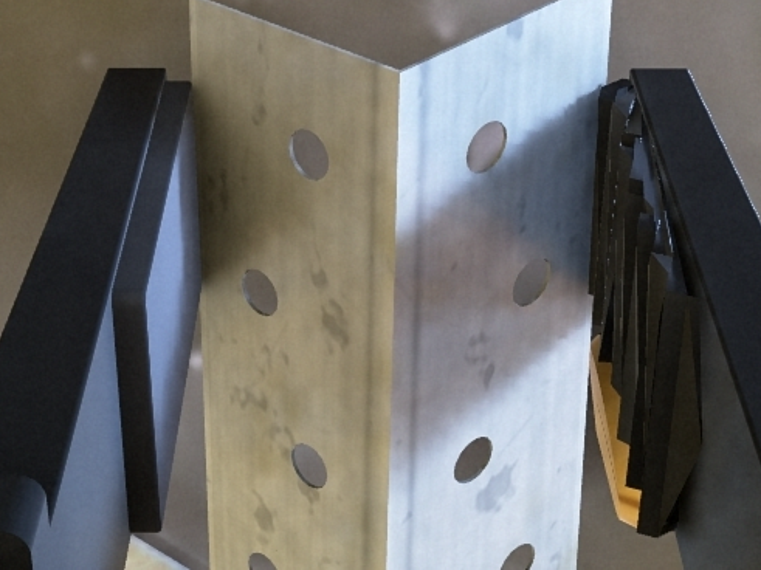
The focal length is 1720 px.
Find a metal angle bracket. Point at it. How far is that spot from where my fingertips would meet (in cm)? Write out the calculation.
Where the fingertips would meet: at (397, 184), depth ≈ 19.7 cm
Metal angle bracket: at (349, 364), depth ≈ 18.8 cm
Forward = object depth - fingertip depth = 18.8 - 19.7 = -0.9 cm
Right of the fingertips ≈ -0.5 cm
Down from the fingertips ≈ 1.9 cm
Total distance = sqrt(forward^2 + right^2 + down^2) = sqrt((-0.9)^2 + (-0.5)^2 + 1.9^2) = 2.2 cm
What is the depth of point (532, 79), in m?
0.183
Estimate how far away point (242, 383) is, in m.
0.203
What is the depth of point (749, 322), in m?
0.145
